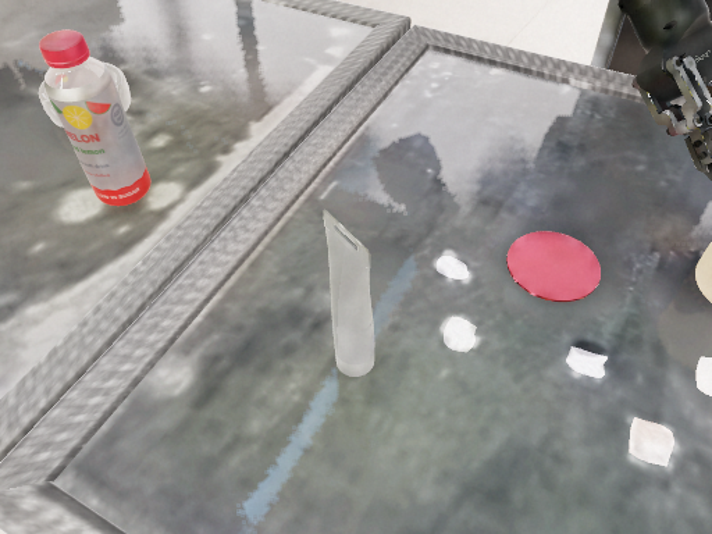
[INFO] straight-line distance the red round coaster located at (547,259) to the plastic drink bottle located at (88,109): 46 centimetres
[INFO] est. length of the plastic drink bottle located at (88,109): 15 centimetres
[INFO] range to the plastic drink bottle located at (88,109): 54 centimetres
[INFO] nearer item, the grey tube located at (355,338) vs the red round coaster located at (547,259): the grey tube
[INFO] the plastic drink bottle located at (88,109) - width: 6 centimetres
